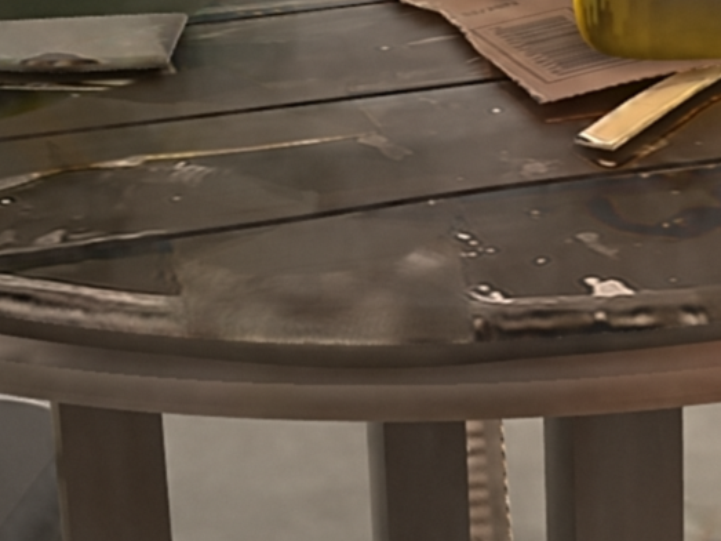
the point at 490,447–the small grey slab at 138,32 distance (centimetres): 98.0
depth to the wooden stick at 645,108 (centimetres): 96.6
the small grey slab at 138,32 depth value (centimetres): 106.9
